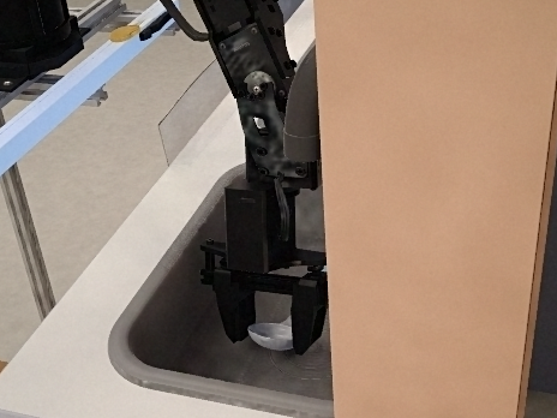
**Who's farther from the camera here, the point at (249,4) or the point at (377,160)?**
point at (249,4)

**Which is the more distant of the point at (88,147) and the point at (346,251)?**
point at (88,147)

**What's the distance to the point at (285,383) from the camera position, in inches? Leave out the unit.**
21.7

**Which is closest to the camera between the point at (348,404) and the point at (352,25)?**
point at (352,25)

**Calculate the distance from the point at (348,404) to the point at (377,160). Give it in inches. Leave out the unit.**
5.1

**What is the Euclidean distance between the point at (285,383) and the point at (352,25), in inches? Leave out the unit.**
12.6

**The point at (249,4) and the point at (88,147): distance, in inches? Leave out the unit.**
66.9

